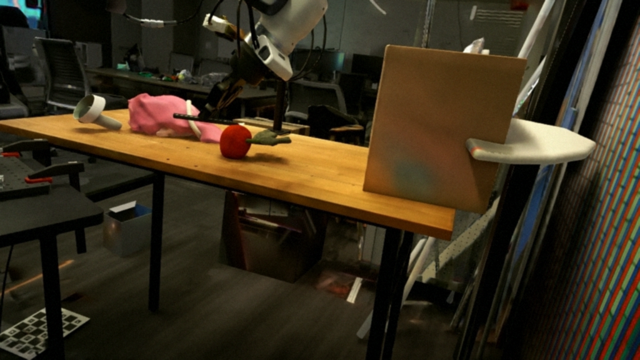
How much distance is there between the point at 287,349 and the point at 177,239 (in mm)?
1142

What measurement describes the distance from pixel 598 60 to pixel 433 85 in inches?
38.61

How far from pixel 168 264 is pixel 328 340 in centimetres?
98.4

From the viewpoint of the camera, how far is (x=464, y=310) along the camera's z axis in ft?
6.177

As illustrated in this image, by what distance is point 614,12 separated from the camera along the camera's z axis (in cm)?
133.9

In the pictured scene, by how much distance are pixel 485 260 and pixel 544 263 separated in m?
0.350

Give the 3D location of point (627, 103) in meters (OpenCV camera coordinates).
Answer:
(0.603, -0.150, 0.795)

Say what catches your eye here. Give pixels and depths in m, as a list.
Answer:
- controller (95,114): 1.075 m
- cardboard box (418,111): 0.819 m
- radish (237,142): 0.988 m

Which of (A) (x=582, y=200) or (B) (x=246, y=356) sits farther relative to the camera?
(B) (x=246, y=356)

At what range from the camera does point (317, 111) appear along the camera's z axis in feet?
7.522

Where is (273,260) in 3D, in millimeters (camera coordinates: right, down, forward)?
(-248, 431, 2154)

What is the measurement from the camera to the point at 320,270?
2.310 meters

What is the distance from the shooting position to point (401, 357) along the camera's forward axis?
1701 mm

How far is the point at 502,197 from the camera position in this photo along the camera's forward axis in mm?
1391

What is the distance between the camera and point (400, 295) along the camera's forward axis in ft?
4.406

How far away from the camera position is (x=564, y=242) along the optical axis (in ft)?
3.250

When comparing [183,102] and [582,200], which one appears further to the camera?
[183,102]

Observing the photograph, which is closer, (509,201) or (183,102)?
(509,201)
